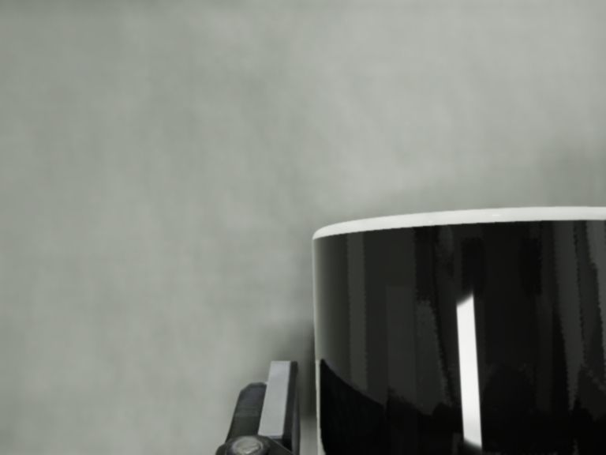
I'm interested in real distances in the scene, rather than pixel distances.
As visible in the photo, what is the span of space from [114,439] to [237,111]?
9.7 centimetres

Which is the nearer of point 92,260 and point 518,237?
point 518,237

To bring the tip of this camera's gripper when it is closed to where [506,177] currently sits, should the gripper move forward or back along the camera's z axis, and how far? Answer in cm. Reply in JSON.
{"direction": "forward", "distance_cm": 3.9}

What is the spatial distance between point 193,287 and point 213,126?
0.152ft

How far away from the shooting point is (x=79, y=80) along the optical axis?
0.164 metres

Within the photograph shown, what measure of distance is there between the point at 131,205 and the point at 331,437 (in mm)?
82

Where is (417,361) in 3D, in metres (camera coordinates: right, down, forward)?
(0.022, 0.025, 0.115)

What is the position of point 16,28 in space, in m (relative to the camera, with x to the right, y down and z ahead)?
(-0.077, -0.053, 0.161)

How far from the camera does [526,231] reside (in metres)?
0.111

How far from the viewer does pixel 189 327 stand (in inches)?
6.60

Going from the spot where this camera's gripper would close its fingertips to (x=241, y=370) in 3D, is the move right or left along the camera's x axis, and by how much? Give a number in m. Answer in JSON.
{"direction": "left", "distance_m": 0.058}

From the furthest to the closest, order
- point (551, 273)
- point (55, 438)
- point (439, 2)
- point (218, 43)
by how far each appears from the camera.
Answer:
point (439, 2) → point (218, 43) → point (55, 438) → point (551, 273)

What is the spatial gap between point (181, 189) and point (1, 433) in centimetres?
7.7

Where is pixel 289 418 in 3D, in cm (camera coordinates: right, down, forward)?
(-0.3, 3.8, 12.0)

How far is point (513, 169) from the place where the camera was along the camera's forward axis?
0.203 meters

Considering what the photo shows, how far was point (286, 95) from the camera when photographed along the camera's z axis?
0.595 feet

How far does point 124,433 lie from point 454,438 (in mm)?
92

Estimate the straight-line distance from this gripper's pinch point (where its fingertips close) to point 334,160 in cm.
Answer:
7.1

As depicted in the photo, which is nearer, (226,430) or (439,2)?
(226,430)

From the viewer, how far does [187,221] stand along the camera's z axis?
17.0 cm

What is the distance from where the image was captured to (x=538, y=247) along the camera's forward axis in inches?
4.34

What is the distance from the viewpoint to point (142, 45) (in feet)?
0.558

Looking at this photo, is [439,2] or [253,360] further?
[439,2]

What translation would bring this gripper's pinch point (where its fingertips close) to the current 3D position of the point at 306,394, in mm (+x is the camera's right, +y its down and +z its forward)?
(-40, 9, 13)

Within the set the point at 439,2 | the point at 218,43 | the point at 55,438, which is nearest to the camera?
the point at 55,438

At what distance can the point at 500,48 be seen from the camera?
0.673 ft
